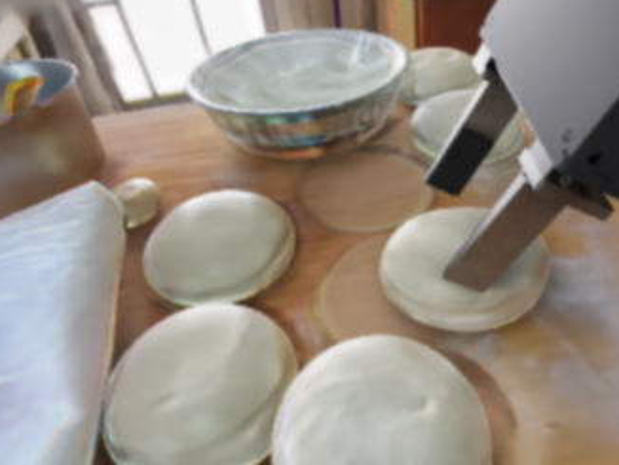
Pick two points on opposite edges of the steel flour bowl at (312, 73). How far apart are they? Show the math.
Actual span ≈ 16.7 cm
Edge pixels: (201, 104), (400, 84)
Span in the image = √((400 − 201)² + (104 − 84)²) = 200 px
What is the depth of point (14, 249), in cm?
31.5
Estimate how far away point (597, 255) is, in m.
0.340
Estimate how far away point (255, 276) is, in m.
0.320
